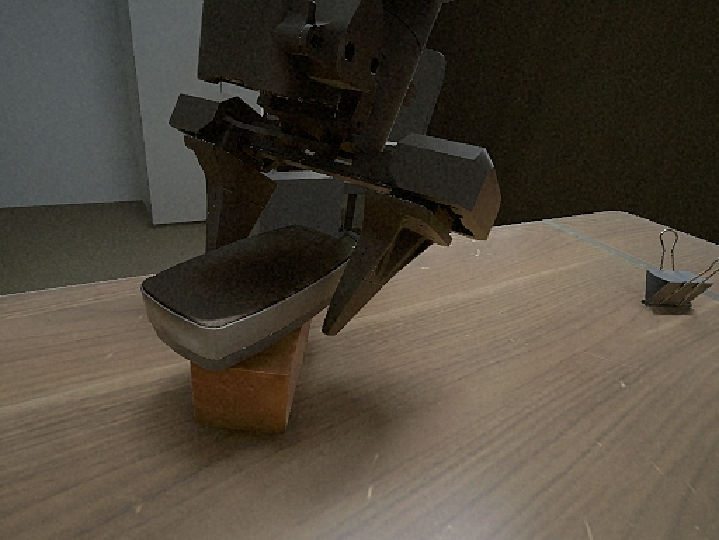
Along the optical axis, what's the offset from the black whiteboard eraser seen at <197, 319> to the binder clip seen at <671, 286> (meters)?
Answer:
0.198 m
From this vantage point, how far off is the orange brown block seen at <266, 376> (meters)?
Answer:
0.179 m
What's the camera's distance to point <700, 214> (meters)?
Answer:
1.552 m
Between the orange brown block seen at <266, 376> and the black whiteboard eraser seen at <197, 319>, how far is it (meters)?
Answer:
0.041 m
